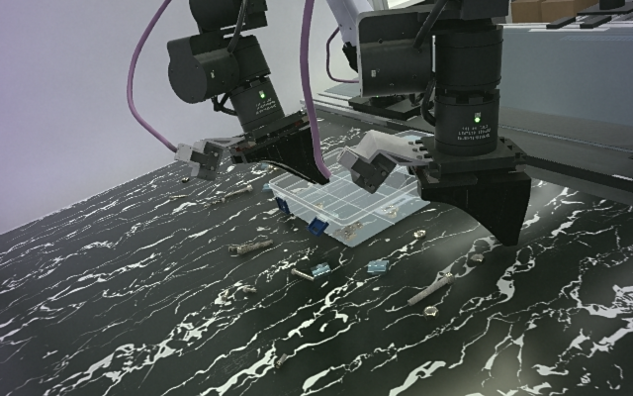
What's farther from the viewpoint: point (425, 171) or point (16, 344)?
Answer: Point (16, 344).
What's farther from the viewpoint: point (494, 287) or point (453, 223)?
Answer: Point (453, 223).
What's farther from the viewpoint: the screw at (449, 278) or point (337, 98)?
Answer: Point (337, 98).
